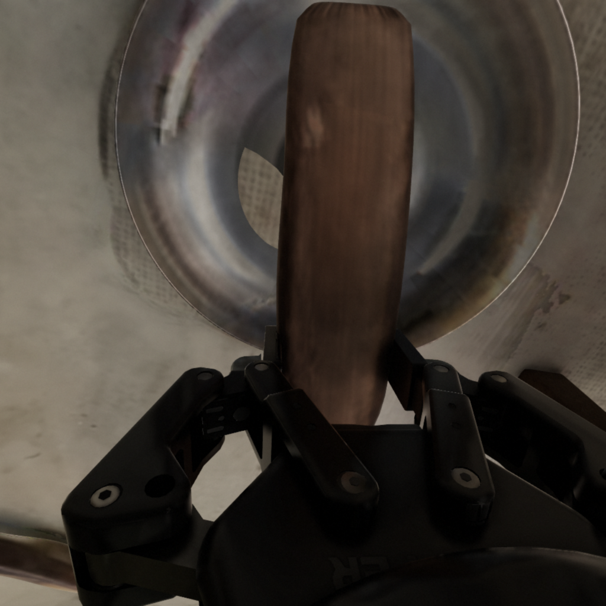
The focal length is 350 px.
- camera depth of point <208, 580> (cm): 6.2
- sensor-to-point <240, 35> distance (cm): 19.6
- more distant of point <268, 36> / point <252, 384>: point <268, 36>
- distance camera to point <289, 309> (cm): 14.8
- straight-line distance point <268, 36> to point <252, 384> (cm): 19.4
